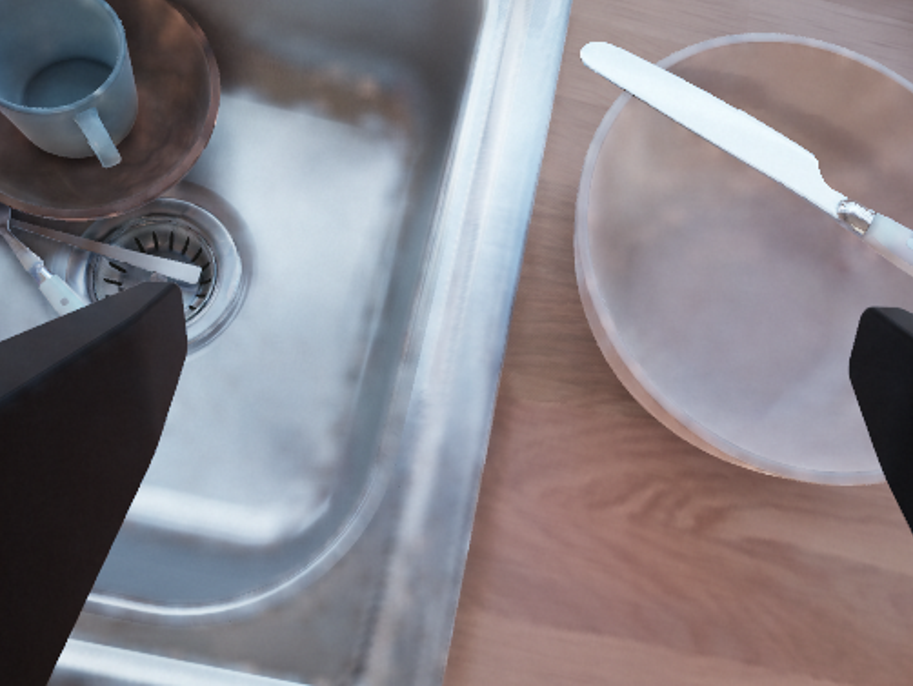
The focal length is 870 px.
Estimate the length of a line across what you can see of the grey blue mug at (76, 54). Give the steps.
Real span ≈ 9.1 cm
Edges: (12, 122), (116, 14)
Apparent span = √((116 - 12)² + (122 - 14)²) = 150 px
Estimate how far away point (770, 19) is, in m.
0.498
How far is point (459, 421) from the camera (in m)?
0.381
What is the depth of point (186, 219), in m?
0.613
